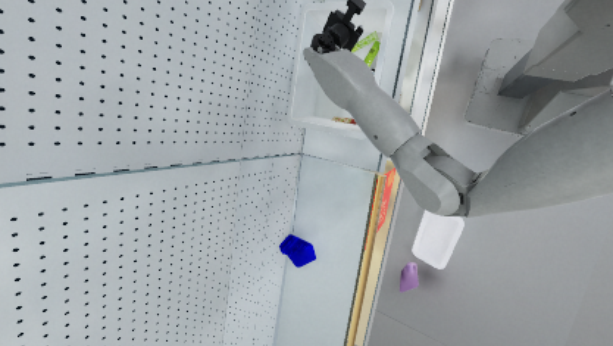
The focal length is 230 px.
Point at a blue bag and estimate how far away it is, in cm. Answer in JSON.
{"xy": [288, 248], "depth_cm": 97.1}
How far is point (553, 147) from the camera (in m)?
0.288
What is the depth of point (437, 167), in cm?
44.8
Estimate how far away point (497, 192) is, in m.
0.357
